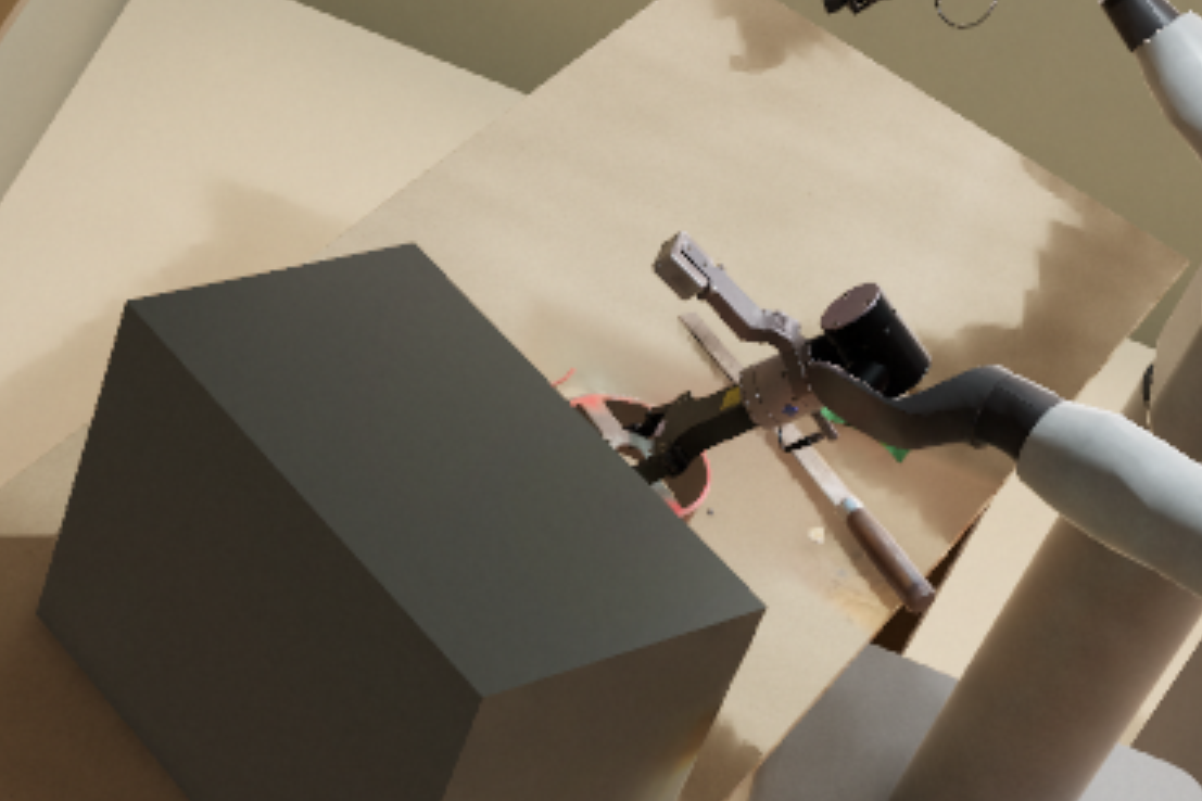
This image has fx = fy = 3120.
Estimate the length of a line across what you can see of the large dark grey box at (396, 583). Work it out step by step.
Actual span ~ 41.5 cm
Endpoints: (182, 788), (579, 410)
Span in pixels = sqrt((579 - 182)**2 + (788 - 410)**2) = 548 px
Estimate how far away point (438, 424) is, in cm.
222.2
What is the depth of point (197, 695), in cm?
229.8
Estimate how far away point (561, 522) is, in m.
2.191
